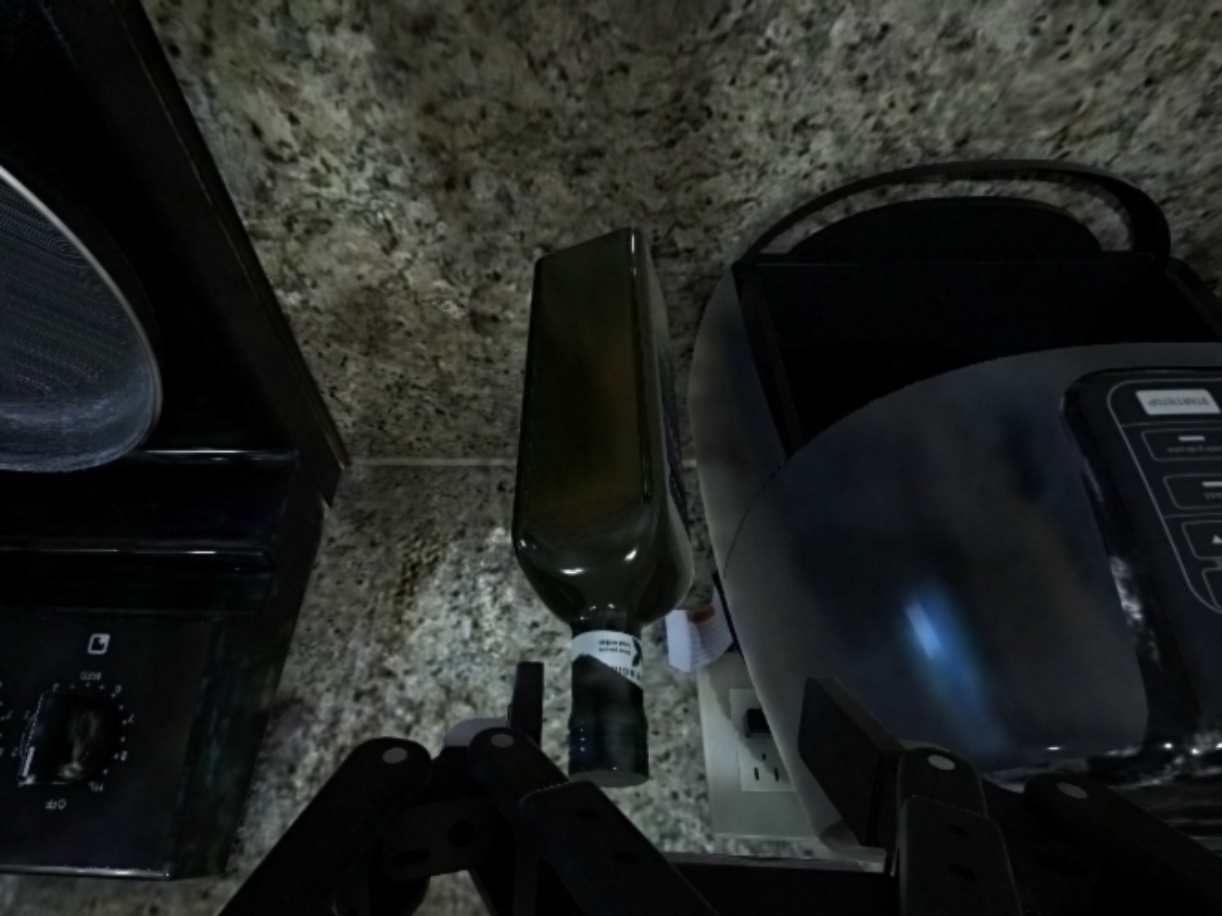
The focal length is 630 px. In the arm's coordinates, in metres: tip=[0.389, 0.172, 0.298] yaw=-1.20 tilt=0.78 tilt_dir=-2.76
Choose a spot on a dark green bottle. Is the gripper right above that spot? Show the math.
Dark green bottle: at (614, 495)
Spot straight below the gripper: (628, 136)
Error right in the image ≈ -0.006 m
Error up in the image ≈ -0.052 m
Image right, in the arm's axes = (cos(yaw), sin(yaw)) = (cos(-1.20), sin(-1.20)) = (0.362, -0.932)
Image up, in the arm's axes = (-sin(yaw), cos(yaw)) = (0.932, 0.362)
Move = error right * image right + error up * image up = -0.006 * (0.362, -0.932) + (-0.052) * (0.932, 0.362) = (-0.051, -0.013) m
New position = tip + move = (0.389, 0.172) + (-0.051, -0.013) = (0.338, 0.159) m
Length of the move = sqrt((-0.051)^2 + (-0.013)^2) = 0.053 m
Lined up (within 0.02 m)? 0.053 >= 0.02, so no
